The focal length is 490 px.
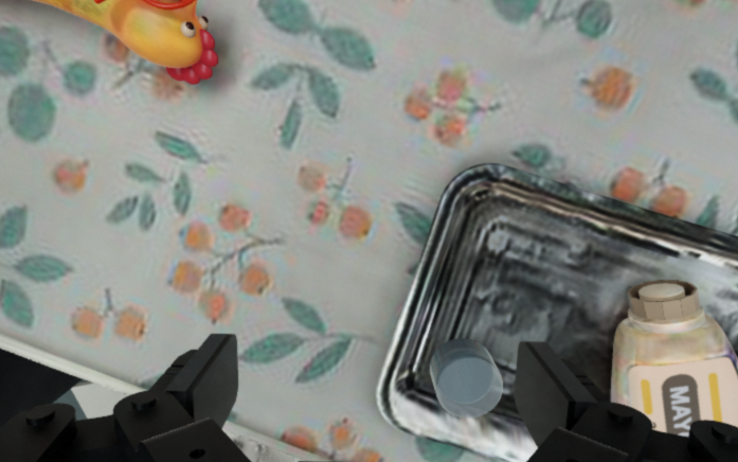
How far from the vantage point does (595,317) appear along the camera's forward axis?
32.6 cm

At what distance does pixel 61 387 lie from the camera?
0.54m

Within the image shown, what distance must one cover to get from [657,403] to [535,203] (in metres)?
0.14

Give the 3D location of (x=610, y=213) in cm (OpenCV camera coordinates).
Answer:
(14.8, -1.1, 30.0)

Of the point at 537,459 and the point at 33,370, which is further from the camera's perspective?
the point at 33,370

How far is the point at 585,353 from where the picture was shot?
330 millimetres

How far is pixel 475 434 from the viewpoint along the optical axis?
1.075 ft

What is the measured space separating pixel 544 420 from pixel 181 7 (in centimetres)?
25.1

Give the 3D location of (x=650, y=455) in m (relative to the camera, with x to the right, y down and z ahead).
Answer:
(0.057, 0.045, 0.099)

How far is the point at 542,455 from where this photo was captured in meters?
0.08

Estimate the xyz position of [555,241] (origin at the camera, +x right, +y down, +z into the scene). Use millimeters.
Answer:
(121, 7, 317)

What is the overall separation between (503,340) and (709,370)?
0.12 metres

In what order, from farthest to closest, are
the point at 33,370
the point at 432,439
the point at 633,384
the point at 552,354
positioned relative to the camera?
the point at 33,370
the point at 432,439
the point at 633,384
the point at 552,354

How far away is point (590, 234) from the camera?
317mm

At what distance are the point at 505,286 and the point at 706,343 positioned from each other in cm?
11.8

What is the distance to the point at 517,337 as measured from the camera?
0.33 meters

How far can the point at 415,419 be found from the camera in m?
0.33

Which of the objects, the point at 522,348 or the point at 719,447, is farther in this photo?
the point at 522,348

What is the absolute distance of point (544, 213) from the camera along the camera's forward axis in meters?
0.31

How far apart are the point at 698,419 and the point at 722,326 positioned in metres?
0.07

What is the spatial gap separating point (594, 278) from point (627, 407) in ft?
0.78

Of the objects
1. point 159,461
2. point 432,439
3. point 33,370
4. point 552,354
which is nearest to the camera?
point 159,461

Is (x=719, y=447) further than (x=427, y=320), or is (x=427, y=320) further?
(x=427, y=320)
